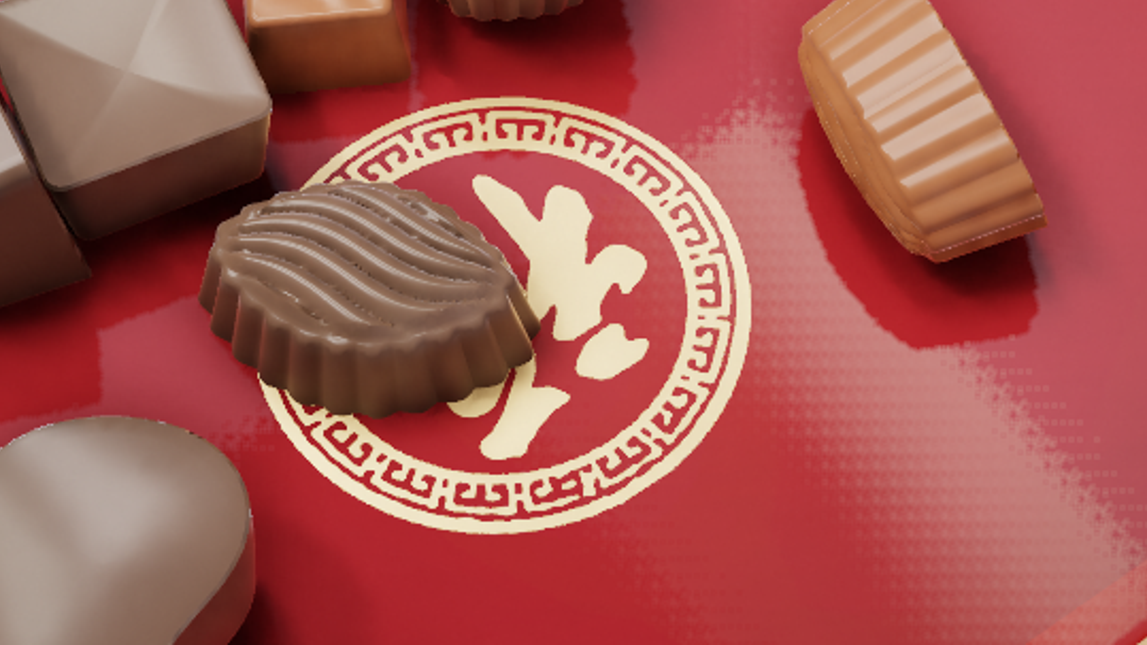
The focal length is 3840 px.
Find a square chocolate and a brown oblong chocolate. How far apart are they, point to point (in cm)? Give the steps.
Square chocolate: at (164, 109), depth ≈ 42.8 cm
Brown oblong chocolate: at (869, 67), depth ≈ 42.4 cm
Offset in the image plane ≈ 7.9 cm
Depth offset = 42.8 - 42.4 = 0.4 cm
Straight-line distance = √(offset in the image plane² + depth offset²) = √(7.9² + 0.4²) = 7.9 cm
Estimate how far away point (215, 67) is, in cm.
43.0
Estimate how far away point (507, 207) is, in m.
0.437
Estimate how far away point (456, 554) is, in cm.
41.3
